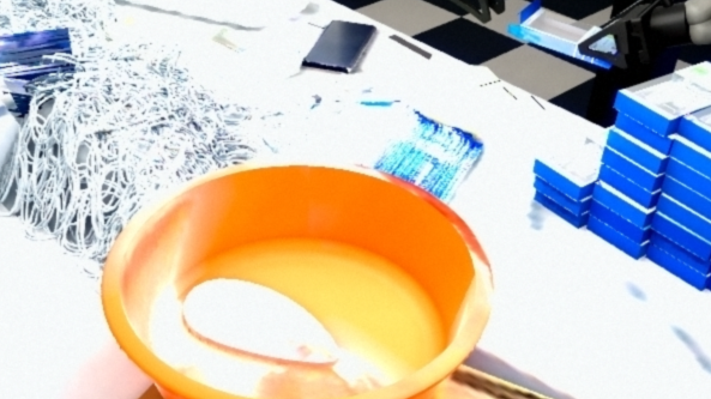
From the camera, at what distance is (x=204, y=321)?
0.801 metres

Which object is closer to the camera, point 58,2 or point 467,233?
point 467,233

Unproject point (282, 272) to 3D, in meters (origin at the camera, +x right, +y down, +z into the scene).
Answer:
(-0.079, 0.079, 0.883)

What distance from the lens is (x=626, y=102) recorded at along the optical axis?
0.901 metres

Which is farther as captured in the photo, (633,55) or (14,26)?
(633,55)

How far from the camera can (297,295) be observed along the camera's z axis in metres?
0.855

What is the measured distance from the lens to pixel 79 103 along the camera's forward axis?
0.953m

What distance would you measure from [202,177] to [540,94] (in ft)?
6.568

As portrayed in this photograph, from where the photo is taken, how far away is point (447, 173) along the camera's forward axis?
3.438 feet

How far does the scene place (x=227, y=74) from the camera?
3.935 ft

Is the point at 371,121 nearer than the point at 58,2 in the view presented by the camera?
Yes

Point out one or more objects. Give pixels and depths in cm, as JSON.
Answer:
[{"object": "orange plastic basin", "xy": [353, 239], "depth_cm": 90.0}]

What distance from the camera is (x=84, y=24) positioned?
4.307 feet

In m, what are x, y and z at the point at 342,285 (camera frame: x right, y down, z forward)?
(-0.015, 0.091, 0.871)

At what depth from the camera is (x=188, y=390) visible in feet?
2.031

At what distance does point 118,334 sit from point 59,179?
328 mm

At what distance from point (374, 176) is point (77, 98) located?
356 millimetres

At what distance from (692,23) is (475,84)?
0.994ft
